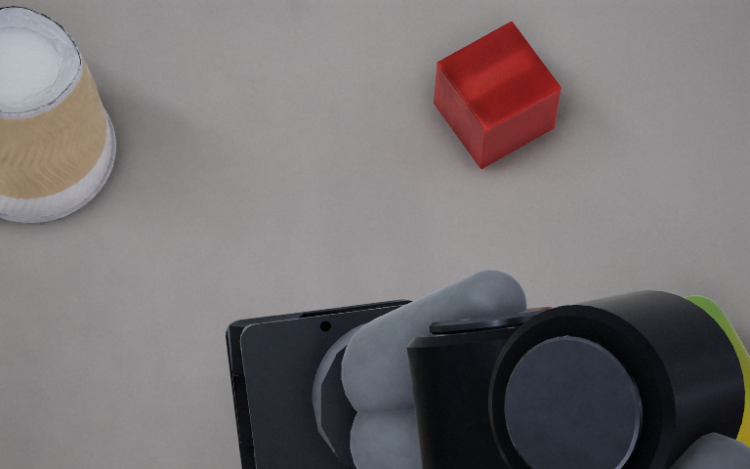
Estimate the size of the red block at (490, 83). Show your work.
Physical size ≈ 5.3 cm
Opposite edges: (468, 44), (525, 144)
Size in pixels = √((525 − 468)² + (144 − 44)²) = 115 px
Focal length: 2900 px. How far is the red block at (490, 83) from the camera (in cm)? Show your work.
Distance from the camera = focal length × physical size / size in pixels = 2900 × 5.3 / 115 = 133.7 cm
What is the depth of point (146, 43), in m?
1.30
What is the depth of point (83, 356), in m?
1.23
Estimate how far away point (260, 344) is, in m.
1.04
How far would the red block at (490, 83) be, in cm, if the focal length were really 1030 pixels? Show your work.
Distance from the camera = focal length × physical size / size in pixels = 1030 × 5.3 / 115 = 47.5 cm
